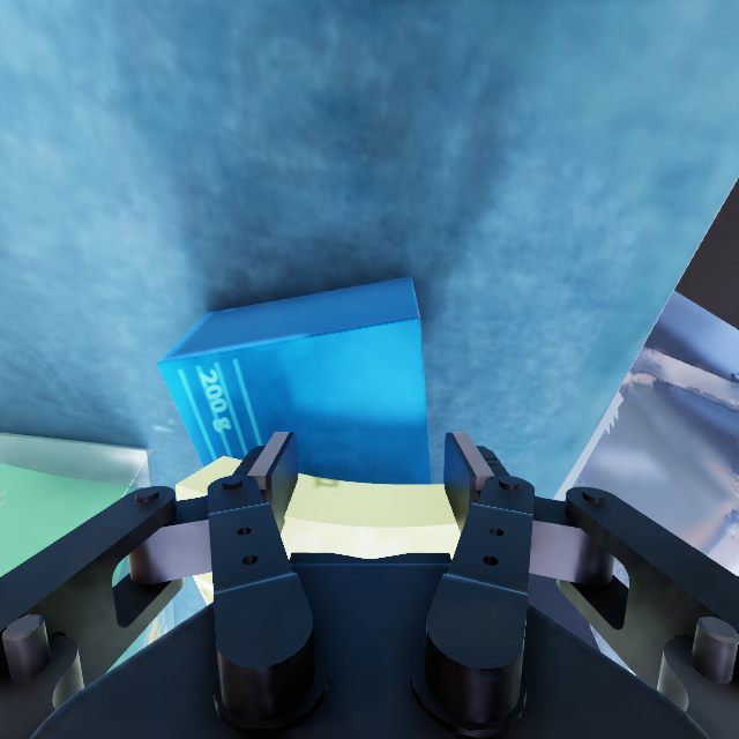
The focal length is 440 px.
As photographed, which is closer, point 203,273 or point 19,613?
point 19,613

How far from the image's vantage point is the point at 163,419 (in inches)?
8.85

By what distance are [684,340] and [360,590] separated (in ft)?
1.44

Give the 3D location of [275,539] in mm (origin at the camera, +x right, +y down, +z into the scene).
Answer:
(-17, 30, 79)

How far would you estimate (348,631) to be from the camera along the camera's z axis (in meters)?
0.07

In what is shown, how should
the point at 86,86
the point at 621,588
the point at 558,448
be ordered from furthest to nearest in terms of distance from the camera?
1. the point at 558,448
2. the point at 86,86
3. the point at 621,588

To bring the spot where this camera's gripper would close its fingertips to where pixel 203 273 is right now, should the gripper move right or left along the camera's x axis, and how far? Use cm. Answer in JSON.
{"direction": "left", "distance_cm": 7.0}

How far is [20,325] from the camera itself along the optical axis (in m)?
0.20

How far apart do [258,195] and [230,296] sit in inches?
1.75

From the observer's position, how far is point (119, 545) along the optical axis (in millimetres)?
87

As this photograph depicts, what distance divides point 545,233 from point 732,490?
0.22 m

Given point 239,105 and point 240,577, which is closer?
point 240,577

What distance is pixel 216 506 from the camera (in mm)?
100

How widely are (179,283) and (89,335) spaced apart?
2.04 inches

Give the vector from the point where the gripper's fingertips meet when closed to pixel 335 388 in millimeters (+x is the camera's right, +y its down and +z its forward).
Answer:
(-13, -25, 6)

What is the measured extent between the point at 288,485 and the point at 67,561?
0.07m

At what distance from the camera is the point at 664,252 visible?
0.18 m

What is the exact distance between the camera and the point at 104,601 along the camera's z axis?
0.08m

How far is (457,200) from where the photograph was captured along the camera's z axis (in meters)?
0.17

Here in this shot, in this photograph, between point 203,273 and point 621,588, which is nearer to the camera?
point 621,588

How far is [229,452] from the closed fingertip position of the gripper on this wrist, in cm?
5.9

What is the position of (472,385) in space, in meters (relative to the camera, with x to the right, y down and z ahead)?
(0.051, 0.008, 0.218)

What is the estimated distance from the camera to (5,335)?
197mm

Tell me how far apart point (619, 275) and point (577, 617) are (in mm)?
464

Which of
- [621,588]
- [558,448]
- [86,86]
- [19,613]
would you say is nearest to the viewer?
[19,613]

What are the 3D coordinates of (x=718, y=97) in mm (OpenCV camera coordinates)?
(123, -96, 155)

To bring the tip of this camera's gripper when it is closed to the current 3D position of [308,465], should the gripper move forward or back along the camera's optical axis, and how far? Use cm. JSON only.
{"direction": "forward", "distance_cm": 2.6}
